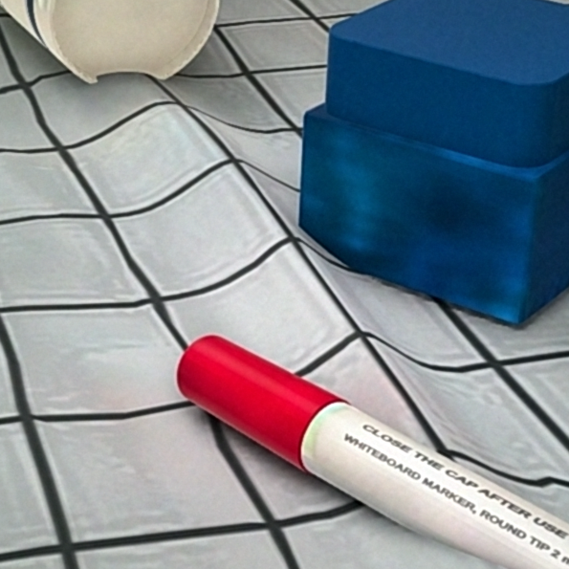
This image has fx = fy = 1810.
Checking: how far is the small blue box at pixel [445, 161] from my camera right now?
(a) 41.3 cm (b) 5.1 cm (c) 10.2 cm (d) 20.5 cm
(a)
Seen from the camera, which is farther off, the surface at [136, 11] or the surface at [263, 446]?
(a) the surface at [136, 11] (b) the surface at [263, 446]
(a)
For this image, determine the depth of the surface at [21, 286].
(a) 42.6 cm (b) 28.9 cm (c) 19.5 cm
(a)
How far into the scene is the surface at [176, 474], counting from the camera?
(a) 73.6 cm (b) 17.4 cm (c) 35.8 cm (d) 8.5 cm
(c)
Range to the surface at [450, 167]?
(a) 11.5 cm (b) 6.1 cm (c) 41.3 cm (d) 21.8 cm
(c)
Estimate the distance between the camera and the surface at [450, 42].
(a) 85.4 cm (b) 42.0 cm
(b)
